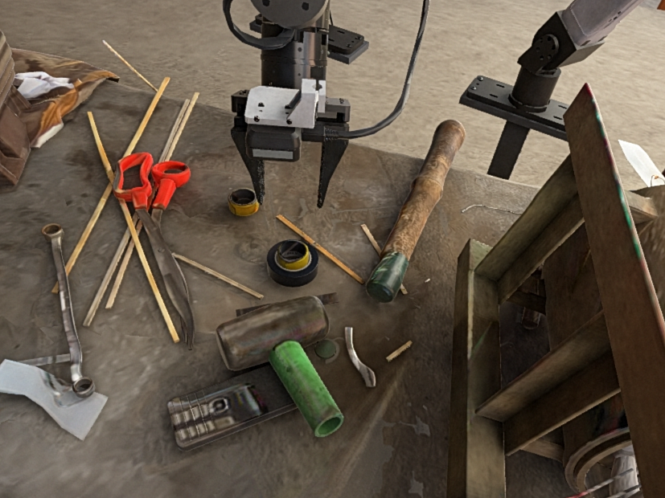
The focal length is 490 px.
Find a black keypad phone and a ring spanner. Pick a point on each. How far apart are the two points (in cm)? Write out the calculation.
Black keypad phone: at (254, 401), depth ≈ 43.1 cm
Ring spanner: at (73, 347), depth ≈ 44.2 cm
Gap across the image ≈ 17.3 cm
Depth gap = 44.2 - 43.1 = 1.1 cm
Total distance = √(gap across the image² + depth gap²) = √(17.3² + 1.1²) = 17.3 cm
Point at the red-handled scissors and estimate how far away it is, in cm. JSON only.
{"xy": [169, 263], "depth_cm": 52.7}
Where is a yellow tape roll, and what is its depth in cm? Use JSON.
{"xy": [240, 191], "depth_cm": 60.1}
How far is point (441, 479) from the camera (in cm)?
41.7
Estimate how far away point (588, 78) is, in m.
1.49
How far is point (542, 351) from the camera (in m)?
0.51
